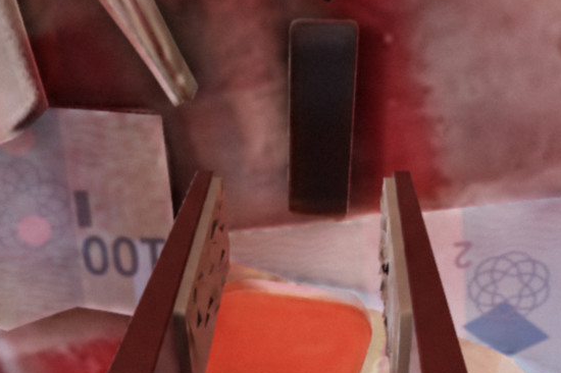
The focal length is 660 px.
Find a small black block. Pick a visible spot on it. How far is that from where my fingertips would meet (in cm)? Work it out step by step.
Where the fingertips would meet: pixel (304, 217), depth ≈ 14.4 cm
Small black block: pixel (316, 139), depth ≈ 17.2 cm
Forward = object depth - fingertip depth = 17.2 - 14.4 = 2.8 cm
Right of the fingertips ≈ 0.2 cm
Down from the fingertips ≈ -1.5 cm
Straight-line distance = √(forward² + right² + down²) = √(2.8² + 0.2² + (-1.5)²) = 3.2 cm
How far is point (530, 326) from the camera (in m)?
0.197
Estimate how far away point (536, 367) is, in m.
0.202
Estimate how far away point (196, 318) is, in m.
0.112
